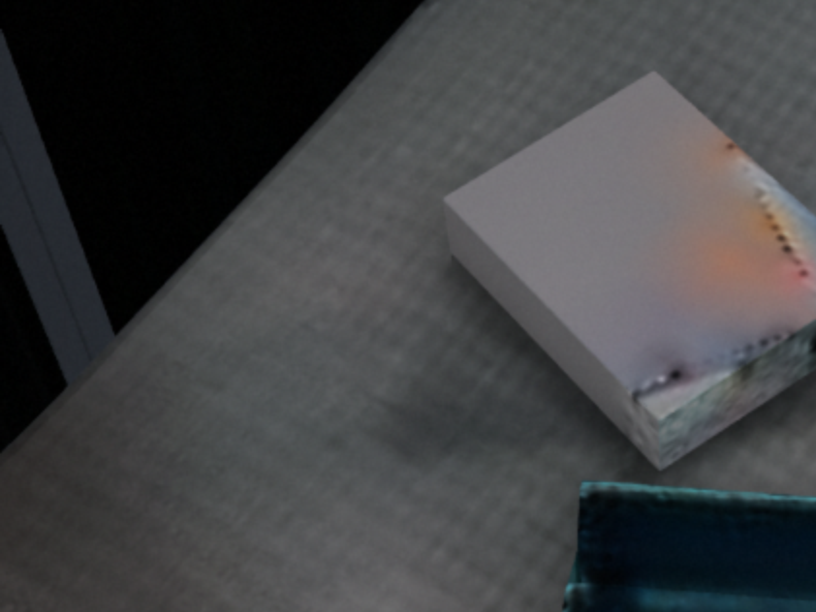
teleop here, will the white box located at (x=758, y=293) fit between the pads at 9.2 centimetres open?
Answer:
no
